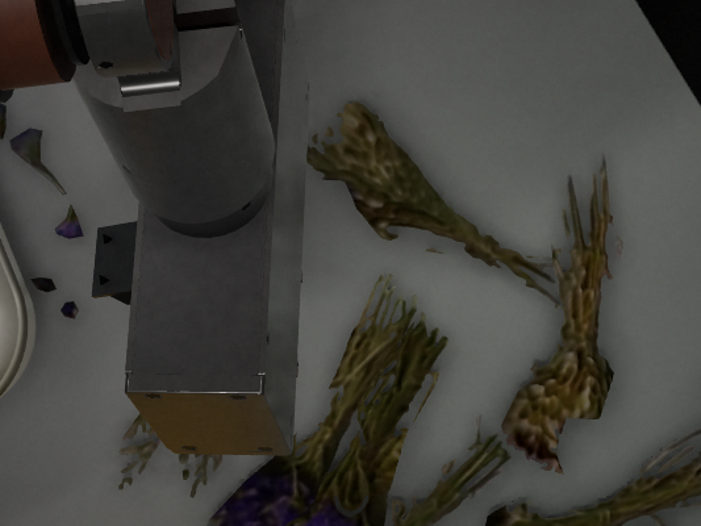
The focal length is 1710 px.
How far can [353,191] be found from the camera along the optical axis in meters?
0.859

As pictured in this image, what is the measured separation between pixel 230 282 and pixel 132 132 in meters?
0.090

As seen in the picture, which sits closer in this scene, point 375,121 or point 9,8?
point 9,8

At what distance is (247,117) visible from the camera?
483 millimetres

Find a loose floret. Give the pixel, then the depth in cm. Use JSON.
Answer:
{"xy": [25, 146], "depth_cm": 88.6}

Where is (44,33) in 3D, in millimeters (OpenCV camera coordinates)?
(-72, -54, 401)

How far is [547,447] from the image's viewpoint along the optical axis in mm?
844

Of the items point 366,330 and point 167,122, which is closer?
point 167,122

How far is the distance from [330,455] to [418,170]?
150mm

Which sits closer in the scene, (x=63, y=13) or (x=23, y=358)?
(x=63, y=13)

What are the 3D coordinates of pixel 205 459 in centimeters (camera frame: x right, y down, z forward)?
(-7.2, 9.8, 85.7)

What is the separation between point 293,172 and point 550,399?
0.920 feet

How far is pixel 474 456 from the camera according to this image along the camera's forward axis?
2.812ft

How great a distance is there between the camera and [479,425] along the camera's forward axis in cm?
86.0

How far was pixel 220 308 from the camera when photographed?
1.753 feet

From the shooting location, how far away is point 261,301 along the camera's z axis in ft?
1.752

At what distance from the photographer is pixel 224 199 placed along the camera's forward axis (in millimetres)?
510

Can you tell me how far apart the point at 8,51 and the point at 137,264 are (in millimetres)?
148
